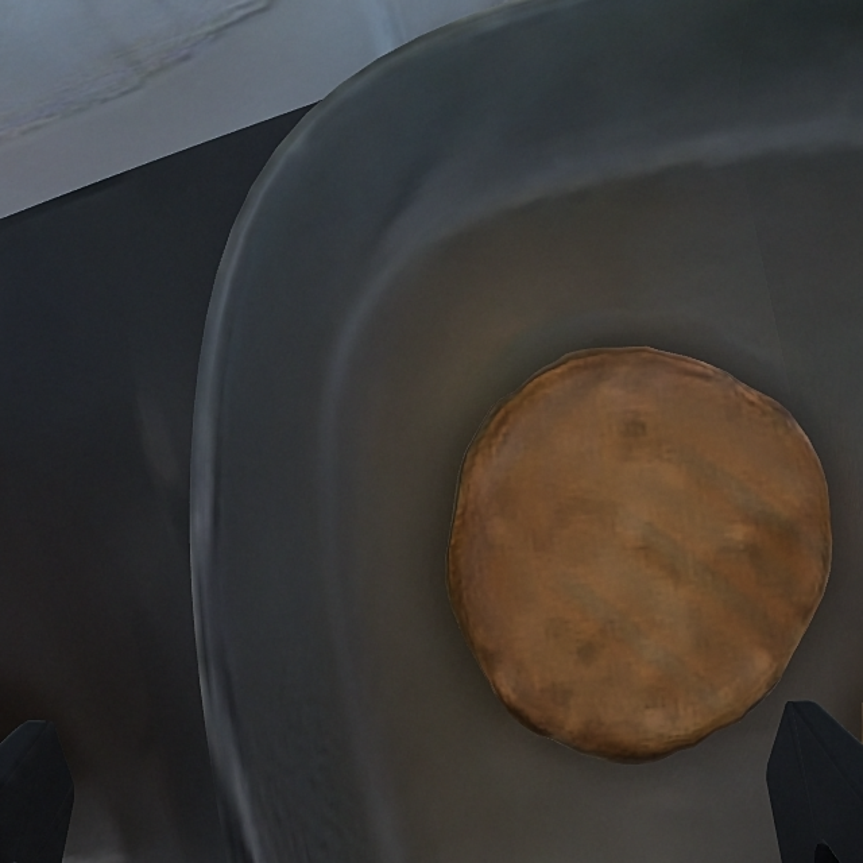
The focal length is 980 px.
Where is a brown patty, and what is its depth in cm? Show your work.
Pixel: (693, 530)
Endpoints: (538, 734), (721, 369)
Span in pixels = sqrt((721 - 538)^2 + (734 - 369)^2) = 408 px
True span ≈ 8.3 cm
Depth = focal length * true span / span in pixels = 980 * 8.3 / 408 = 19.9 cm
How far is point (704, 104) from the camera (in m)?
0.222
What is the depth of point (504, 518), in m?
0.203
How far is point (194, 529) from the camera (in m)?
0.182
